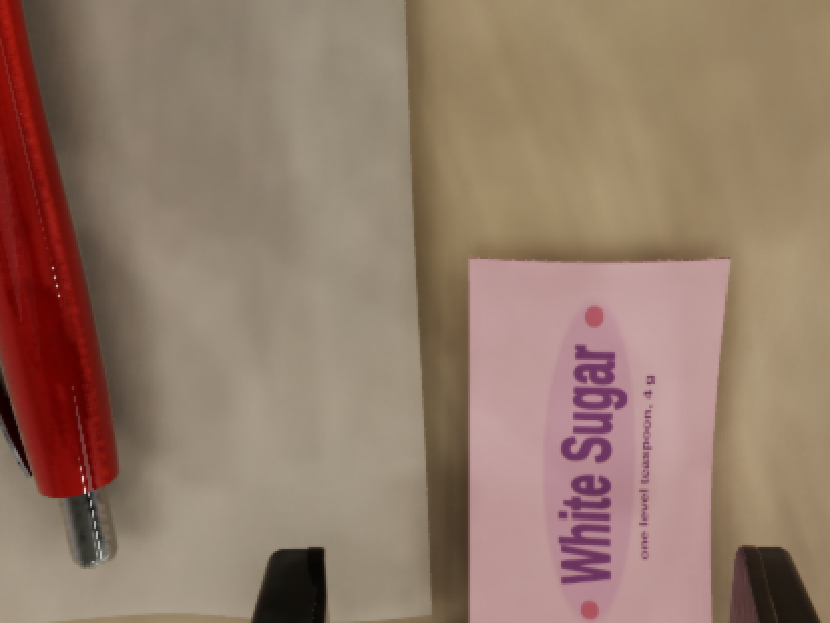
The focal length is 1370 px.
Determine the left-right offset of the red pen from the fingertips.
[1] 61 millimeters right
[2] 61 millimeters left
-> 2
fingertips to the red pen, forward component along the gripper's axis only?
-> 8 millimeters
